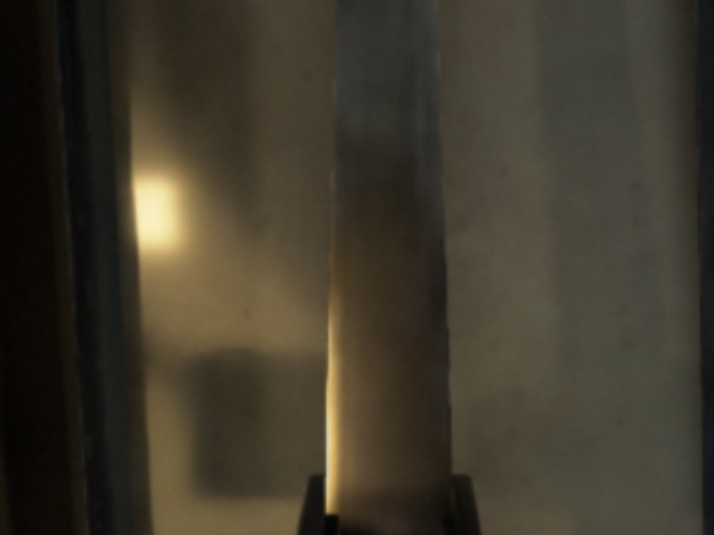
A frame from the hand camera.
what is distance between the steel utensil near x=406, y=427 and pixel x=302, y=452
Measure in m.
Around 0.060 meters
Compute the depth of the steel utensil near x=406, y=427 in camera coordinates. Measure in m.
Around 0.160 meters
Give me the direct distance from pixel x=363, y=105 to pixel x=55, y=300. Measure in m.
Around 0.062 meters
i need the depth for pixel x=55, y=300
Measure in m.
Around 0.177 meters
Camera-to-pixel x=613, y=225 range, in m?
Around 0.205 meters
